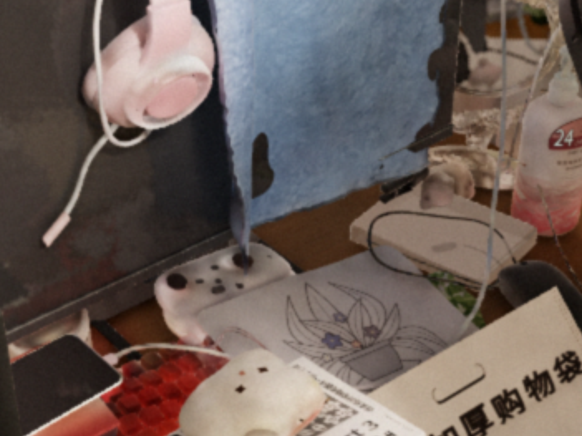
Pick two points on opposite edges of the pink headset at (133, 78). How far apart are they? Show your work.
Real size ≈ 9.1 cm
Edges: (88, 71), (208, 90)
Apparent size = √((208 − 88)² + (90 − 71)²) = 121 px
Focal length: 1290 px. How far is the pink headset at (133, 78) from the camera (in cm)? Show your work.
Depth = focal length × real size / apparent size = 1290 × 9.1 / 121 = 97.0 cm
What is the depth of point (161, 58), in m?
0.898
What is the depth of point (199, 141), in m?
1.040
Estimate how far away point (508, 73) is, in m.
1.258
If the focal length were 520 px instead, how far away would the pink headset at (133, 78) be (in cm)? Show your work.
Depth = focal length × real size / apparent size = 520 × 9.1 / 121 = 39.1 cm
